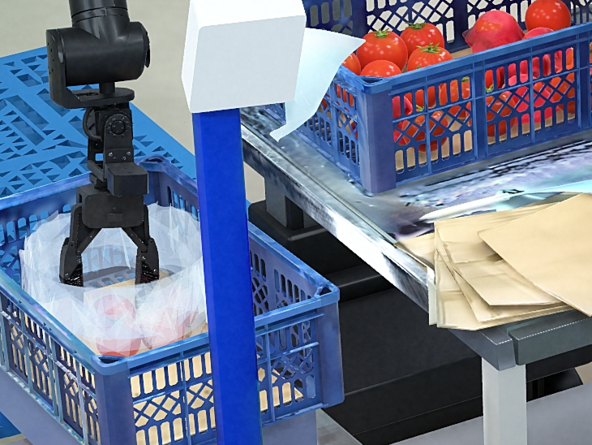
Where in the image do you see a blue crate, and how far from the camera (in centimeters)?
[122,425], 409.8 centimeters

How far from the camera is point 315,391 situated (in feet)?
13.926

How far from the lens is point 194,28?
3.810 meters

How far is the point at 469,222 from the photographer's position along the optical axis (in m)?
4.168

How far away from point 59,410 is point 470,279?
581 mm

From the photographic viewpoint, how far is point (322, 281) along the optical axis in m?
4.218

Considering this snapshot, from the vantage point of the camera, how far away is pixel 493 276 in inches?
158.68

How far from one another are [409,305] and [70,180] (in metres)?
0.798

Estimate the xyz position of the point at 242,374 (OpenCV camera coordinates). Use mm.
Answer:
(-65, 185, 4051)

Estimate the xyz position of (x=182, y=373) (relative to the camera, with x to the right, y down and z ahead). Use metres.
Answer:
(-0.140, 0.187, 4.119)

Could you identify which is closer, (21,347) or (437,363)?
(21,347)

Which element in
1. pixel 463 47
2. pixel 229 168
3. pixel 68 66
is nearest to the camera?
pixel 229 168

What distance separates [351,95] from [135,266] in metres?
0.369

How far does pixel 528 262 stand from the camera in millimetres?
4038

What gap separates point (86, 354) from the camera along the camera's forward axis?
13.406ft

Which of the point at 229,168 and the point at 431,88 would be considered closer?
the point at 229,168

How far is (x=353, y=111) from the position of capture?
429.3cm

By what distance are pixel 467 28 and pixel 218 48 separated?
92.1 centimetres
